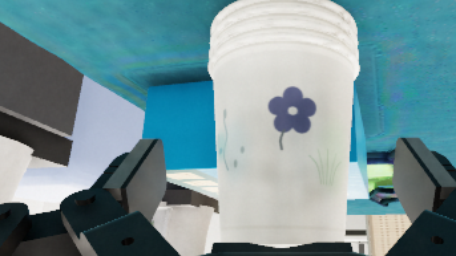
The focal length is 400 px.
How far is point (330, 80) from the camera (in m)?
0.17
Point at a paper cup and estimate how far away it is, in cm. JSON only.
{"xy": [303, 28], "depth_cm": 16.8}
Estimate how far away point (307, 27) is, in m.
0.17
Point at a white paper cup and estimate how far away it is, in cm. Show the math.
Pixel: (269, 98)
Opposite edges: (283, 32), (283, 246)
Size in pixels = 246 - 32 = 214 px
True size ≈ 8.4 cm
Depth = focal length * true size / size in pixels = 400 * 8.4 / 214 = 15.7 cm
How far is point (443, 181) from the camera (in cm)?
11.3
